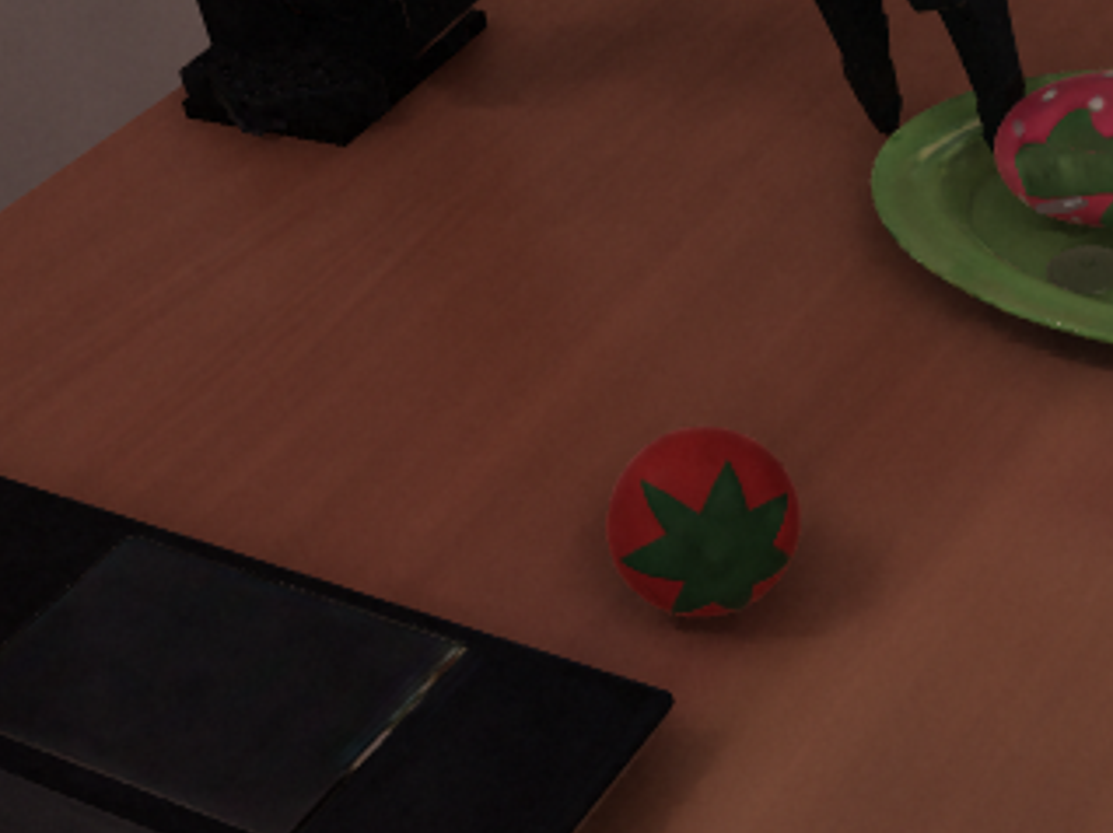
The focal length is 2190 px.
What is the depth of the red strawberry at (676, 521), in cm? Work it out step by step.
Real span ~ 5.3 cm
Edge pixels: (606, 521), (801, 521)
Span in the image = 801 - 606 = 195 px
Depth = focal length * real span / span in the image = 2190 * 5.3 / 195 = 59.5 cm
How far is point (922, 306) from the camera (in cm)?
71.4
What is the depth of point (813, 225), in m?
0.758
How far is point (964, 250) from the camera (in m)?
0.713
